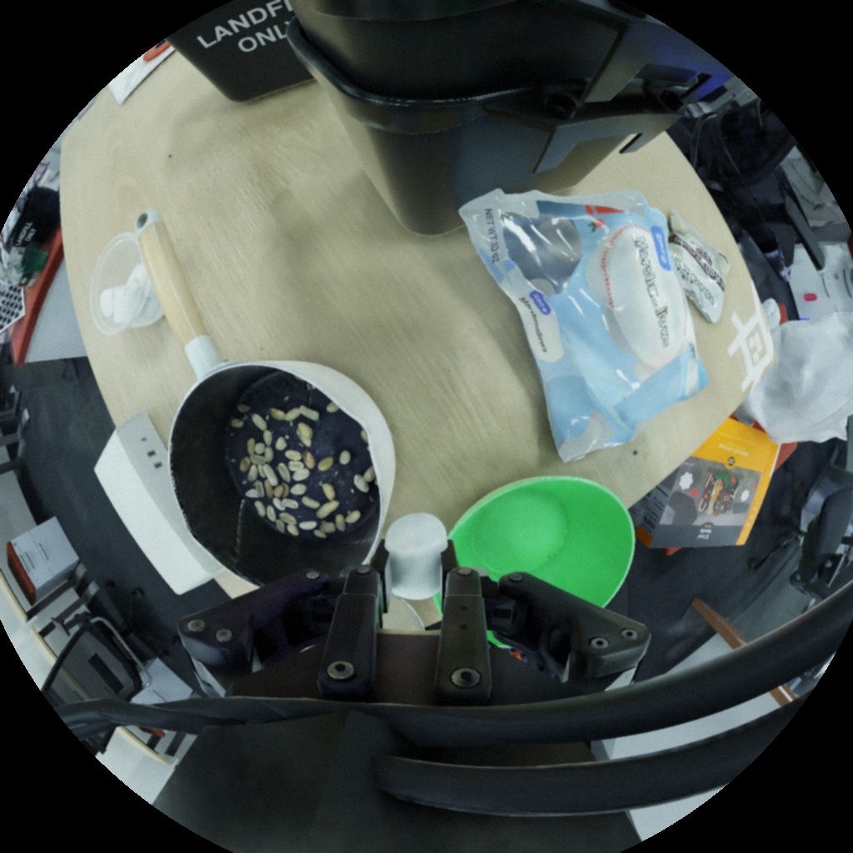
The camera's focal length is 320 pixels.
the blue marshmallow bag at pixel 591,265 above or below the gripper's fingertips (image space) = above
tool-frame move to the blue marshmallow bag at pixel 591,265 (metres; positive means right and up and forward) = [0.105, 0.163, 0.010]
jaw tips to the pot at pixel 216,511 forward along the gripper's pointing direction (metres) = 0.069
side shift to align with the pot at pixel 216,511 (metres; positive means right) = -0.170
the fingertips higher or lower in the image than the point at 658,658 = higher
